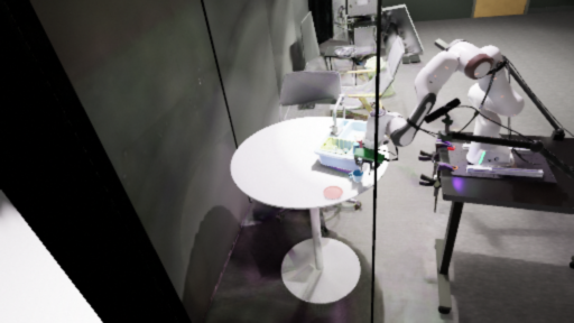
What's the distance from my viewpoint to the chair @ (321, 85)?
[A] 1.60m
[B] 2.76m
[B] 2.76m
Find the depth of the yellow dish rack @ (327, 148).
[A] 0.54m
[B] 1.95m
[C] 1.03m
[B] 1.95m
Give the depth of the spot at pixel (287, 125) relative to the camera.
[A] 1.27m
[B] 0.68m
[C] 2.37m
[C] 2.37m
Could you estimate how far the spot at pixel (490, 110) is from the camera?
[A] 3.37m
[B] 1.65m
[B] 1.65m
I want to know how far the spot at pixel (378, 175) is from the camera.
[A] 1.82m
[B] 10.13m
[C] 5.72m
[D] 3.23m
[A] 1.82m
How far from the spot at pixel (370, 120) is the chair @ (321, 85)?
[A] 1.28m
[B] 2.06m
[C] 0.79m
[A] 1.28m
